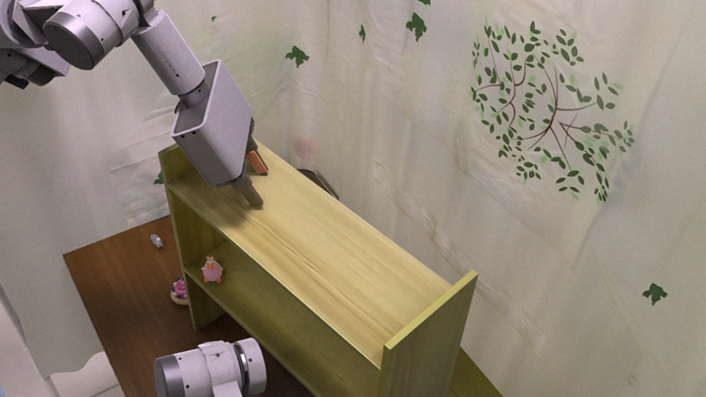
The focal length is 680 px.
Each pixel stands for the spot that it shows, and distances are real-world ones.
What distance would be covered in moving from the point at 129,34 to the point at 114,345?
617 mm

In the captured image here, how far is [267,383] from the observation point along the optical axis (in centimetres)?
108.5

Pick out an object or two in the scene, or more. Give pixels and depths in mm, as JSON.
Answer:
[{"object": "small pink animal toy", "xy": [212, 274], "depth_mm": 999}]

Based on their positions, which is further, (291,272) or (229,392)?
(291,272)

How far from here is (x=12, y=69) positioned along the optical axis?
0.909 metres

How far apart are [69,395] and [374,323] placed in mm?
1409

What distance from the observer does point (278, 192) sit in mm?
909

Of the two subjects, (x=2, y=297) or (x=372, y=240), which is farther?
(x=2, y=297)

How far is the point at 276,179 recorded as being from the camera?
0.926m

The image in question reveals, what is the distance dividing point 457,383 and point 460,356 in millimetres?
52

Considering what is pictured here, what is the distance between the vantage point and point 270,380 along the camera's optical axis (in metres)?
1.089

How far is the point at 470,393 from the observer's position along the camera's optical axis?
108.8cm

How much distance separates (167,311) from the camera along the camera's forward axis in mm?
1177

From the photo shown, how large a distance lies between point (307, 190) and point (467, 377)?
1.434 ft

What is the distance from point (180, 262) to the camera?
103.0 cm

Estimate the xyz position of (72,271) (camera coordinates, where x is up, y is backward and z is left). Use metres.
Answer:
(-0.132, -1.231, 0.509)

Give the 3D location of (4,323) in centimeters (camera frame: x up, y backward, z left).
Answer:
(-37.1, -201.5, 103.3)

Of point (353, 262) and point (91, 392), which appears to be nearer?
point (353, 262)
